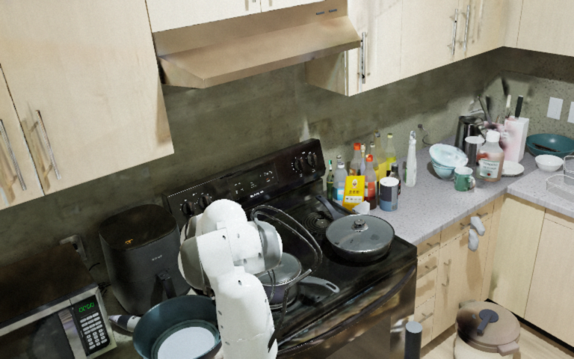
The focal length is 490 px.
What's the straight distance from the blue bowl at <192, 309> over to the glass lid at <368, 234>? Roughly 0.71 m.
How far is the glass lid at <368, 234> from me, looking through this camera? Roughly 1.89 m.
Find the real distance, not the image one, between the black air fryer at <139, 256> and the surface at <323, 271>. Roughly 0.67 m.
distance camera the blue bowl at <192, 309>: Roughly 1.69 m.
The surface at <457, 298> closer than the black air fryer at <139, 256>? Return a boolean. False
